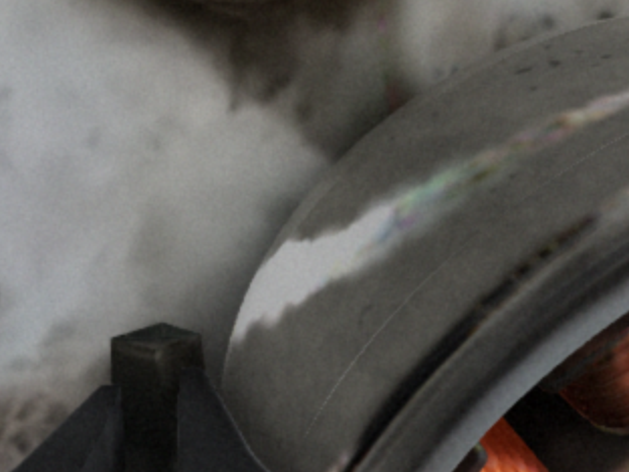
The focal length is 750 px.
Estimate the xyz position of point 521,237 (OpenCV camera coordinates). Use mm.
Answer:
(18, 0, 68)

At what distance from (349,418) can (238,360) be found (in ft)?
0.091

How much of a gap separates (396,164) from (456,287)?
22 millimetres

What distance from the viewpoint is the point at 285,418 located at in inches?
3.20

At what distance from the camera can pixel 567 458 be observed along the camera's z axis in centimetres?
8.0

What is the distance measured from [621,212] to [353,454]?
31mm

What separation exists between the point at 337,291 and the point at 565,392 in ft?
0.079

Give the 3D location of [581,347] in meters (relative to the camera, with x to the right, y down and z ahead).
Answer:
(0.024, 0.010, 0.072)

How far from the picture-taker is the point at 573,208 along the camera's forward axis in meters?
0.067

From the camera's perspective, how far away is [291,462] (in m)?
0.078

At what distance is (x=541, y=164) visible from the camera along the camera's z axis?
0.074 metres

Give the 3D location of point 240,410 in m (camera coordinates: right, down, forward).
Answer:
(-0.009, 0.022, 0.093)

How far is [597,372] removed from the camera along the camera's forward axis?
0.235ft

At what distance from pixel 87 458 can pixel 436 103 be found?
0.057 m

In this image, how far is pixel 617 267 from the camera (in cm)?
6.5

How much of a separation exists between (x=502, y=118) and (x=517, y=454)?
3.5cm

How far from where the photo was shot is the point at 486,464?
7.6 cm

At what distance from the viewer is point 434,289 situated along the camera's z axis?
0.230 feet
